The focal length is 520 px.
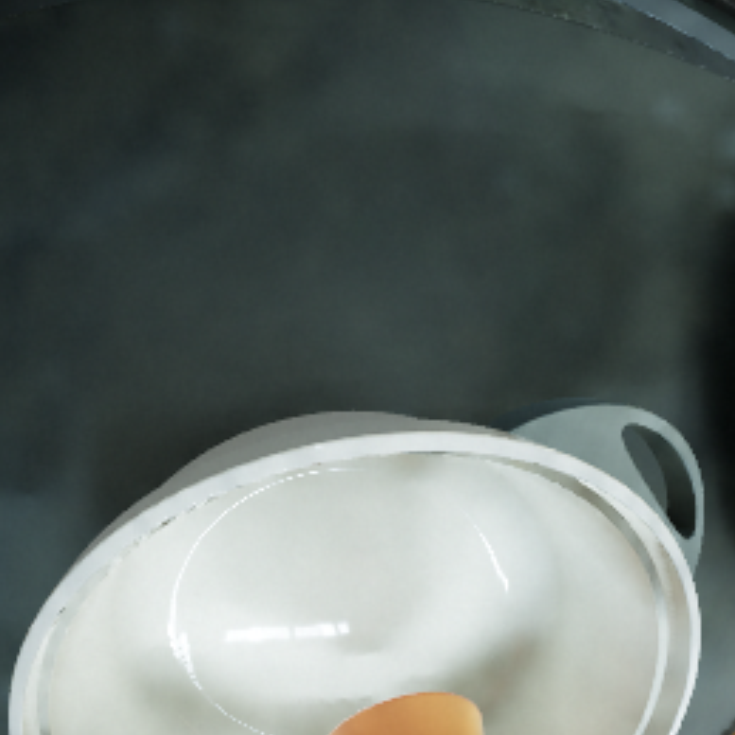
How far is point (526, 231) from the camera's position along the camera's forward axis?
4.64 inches

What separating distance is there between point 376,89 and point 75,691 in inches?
5.38

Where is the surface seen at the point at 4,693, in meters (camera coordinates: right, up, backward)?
(-0.101, -0.086, -0.097)

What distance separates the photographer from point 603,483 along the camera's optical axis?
0.06m

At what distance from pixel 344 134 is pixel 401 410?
0.06 m

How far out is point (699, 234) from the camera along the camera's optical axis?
13.0cm

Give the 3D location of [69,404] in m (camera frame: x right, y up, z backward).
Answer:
(-0.064, -0.007, -0.099)

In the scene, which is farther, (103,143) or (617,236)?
(617,236)

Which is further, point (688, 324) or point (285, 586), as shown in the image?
point (688, 324)

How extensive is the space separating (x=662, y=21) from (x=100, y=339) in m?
0.19

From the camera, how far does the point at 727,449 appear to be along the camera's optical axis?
0.450 ft

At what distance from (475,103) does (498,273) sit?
1.69 inches

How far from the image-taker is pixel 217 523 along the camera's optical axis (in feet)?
0.34

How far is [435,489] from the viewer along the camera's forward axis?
113 mm

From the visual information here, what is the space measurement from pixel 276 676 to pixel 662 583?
3.55 inches

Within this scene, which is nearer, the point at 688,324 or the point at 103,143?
the point at 103,143

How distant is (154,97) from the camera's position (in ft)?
0.33

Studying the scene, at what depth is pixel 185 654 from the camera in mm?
104

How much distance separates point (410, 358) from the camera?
114 mm

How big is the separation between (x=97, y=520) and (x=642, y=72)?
0.19 metres

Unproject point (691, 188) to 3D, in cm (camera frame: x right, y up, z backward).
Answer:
(9.6, 5.6, -12.8)
